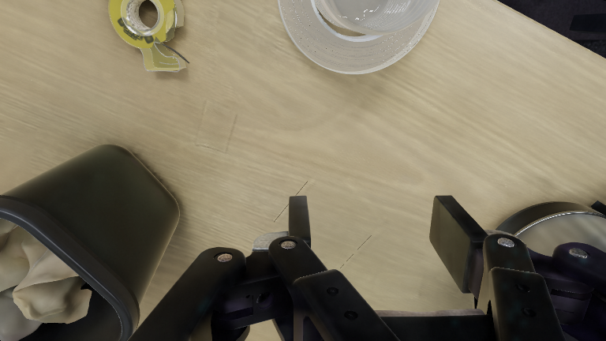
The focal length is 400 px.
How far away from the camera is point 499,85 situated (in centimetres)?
35.8

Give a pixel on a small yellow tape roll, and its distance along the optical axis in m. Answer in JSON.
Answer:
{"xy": [161, 57], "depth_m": 0.327}

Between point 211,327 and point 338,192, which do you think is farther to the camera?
point 338,192

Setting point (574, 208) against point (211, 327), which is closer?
point (211, 327)

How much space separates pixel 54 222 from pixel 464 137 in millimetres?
332

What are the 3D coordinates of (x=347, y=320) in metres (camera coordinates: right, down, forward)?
(0.009, 0.031, 0.083)

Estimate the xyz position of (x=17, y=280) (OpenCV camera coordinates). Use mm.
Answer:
(-224, 87, 317)

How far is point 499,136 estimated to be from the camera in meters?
0.37

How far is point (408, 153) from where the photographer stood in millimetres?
380

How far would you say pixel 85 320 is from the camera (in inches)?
13.36

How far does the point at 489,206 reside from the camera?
1.312 feet

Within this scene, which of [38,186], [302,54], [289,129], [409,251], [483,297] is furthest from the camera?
[409,251]

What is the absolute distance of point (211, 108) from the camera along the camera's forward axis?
0.36 m

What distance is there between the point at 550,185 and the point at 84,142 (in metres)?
0.45

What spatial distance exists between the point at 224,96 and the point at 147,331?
294 millimetres

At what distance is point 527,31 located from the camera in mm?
342

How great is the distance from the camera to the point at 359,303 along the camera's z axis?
0.09 metres
